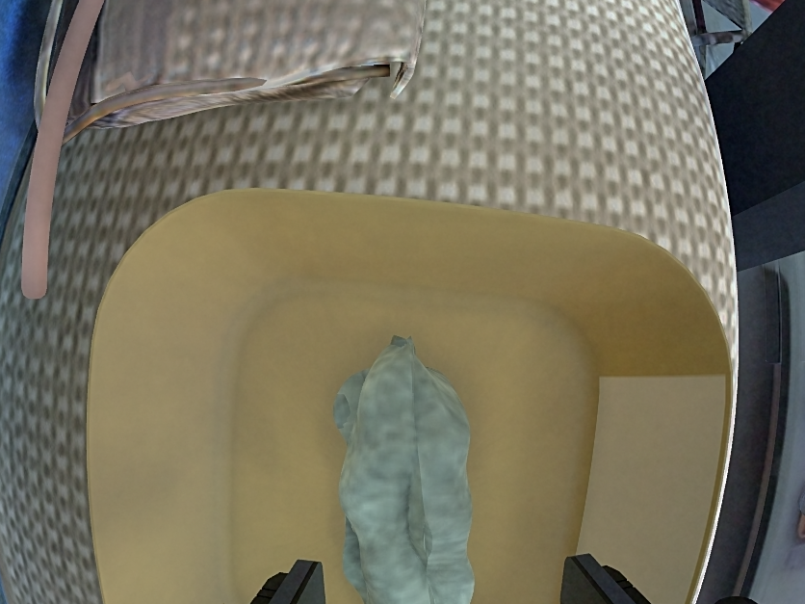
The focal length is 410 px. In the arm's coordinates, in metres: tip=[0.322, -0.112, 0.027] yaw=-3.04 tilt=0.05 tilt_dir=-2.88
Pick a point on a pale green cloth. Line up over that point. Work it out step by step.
Pale green cloth: at (397, 455)
Spot straight below the gripper: (438, 558)
Offset right in the image ≈ -0.013 m
Offset up in the image ≈ 0.040 m
Image right, in the arm's axes = (cos(yaw), sin(yaw)) = (cos(-3.04), sin(-3.04)) = (-0.995, -0.101)
Image up, in the arm's axes = (-sin(yaw), cos(yaw)) = (0.101, -0.995)
Move = offset right × image right + offset up × image up = -0.013 × (-0.995, -0.101) + 0.040 × (0.101, -0.995) = (0.017, -0.038) m
Goal = tip + move = (0.322, -0.112) + (0.017, -0.038) = (0.339, -0.150) m
Length of the move = √(0.017² + (-0.038)²) = 0.042 m
Already lined up (within 0.02 m)? 0.042 ≥ 0.02, so no
